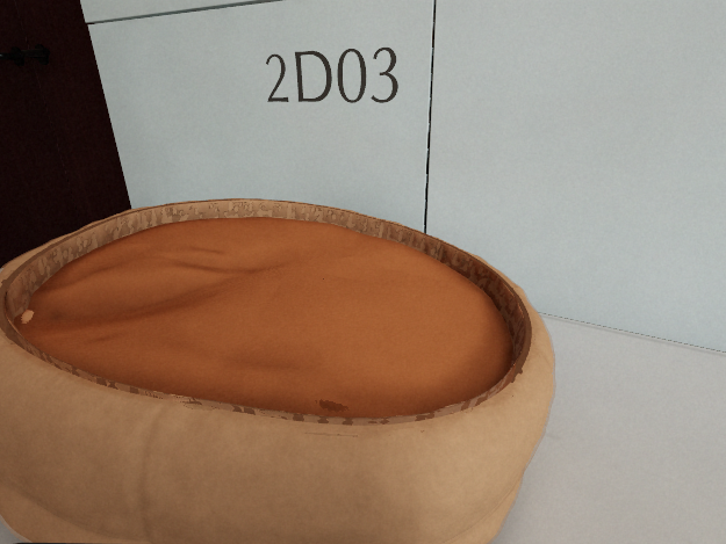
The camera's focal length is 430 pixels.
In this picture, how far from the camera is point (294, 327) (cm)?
Approximately 15.2 cm.
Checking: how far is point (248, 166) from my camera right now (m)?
Roughly 0.409 m.
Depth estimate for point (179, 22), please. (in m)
Around 0.387 m.
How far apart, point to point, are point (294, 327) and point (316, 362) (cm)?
approx 1.8 cm
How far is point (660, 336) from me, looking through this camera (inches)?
11.3 in from the camera.
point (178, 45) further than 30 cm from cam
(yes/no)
yes
